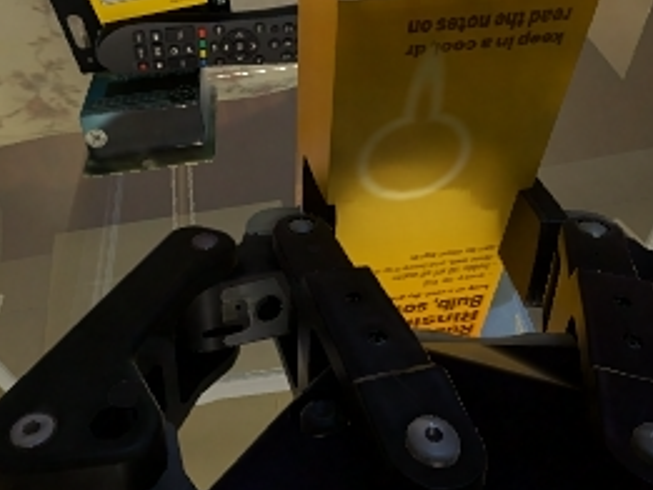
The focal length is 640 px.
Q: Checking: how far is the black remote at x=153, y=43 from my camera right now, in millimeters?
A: About 450 mm
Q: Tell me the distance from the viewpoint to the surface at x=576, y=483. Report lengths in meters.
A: About 0.081 m
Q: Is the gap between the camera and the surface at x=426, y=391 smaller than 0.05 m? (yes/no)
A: No
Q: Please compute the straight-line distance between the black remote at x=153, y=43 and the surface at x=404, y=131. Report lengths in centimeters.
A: About 37.5 cm
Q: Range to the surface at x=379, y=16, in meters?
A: About 0.105 m
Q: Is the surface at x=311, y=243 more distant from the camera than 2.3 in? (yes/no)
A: Yes
